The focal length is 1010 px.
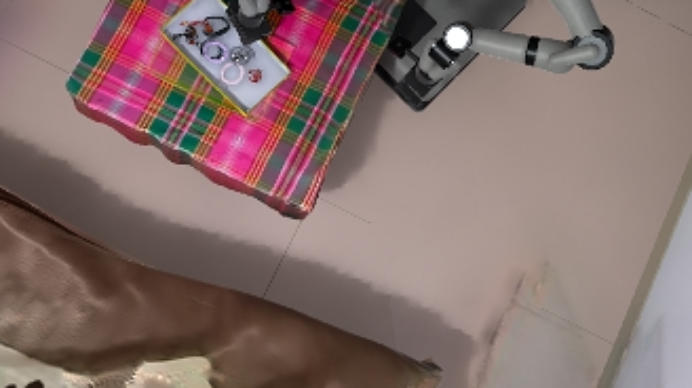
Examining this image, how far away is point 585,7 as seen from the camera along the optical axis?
202.9 cm

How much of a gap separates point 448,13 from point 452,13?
12 millimetres

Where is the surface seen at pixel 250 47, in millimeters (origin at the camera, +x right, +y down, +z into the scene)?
(-229, -351, 2409)

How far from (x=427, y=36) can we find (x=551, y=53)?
2.579 feet

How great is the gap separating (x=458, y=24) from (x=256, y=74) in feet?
1.75

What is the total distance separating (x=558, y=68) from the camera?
6.858ft

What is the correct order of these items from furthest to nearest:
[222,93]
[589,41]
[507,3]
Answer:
[507,3], [222,93], [589,41]

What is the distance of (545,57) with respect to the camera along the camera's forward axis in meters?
2.09

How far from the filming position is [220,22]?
2.41 meters

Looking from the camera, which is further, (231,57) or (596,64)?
(231,57)

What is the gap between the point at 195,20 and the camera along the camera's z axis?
240.7 centimetres

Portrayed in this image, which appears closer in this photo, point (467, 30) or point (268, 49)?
point (467, 30)

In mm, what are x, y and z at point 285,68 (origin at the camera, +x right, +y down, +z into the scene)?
(-143, -300, 2402)

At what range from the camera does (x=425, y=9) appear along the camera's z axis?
9.292ft

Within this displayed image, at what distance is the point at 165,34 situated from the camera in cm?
239.3

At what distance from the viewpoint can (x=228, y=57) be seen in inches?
94.72

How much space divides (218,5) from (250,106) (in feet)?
0.85

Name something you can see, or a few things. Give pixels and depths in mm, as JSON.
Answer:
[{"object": "open box", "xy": [203, 7], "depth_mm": 2414}]
